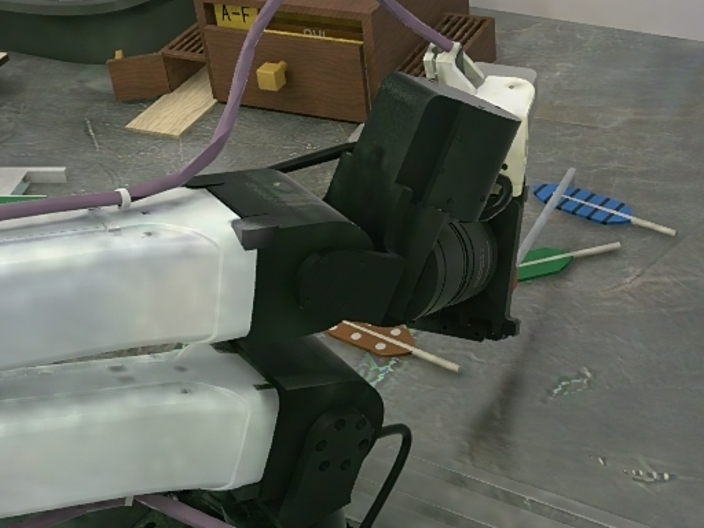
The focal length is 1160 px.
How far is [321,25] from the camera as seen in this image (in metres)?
1.077

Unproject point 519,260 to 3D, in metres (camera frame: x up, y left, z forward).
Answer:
(0.002, -0.117, 0.806)

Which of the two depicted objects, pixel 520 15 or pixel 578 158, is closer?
pixel 578 158

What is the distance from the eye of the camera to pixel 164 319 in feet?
1.614

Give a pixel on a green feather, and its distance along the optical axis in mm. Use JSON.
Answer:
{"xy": [542, 267], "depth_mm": 870}

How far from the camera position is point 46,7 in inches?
47.05

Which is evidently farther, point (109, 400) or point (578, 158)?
point (578, 158)

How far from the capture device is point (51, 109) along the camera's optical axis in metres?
1.176

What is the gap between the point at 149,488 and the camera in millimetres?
530

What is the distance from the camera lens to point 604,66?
1.132 m

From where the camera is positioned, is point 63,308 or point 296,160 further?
point 296,160

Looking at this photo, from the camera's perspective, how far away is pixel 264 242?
1.631 feet

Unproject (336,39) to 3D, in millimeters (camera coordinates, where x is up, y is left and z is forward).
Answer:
(203, 14, 1054)

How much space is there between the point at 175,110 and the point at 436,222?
63.1 centimetres

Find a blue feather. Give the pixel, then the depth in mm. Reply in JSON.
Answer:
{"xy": [587, 208], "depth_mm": 927}

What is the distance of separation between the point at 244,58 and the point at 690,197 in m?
0.496

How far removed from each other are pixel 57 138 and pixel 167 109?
107 millimetres

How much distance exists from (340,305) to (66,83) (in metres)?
0.780

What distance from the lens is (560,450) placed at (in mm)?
721
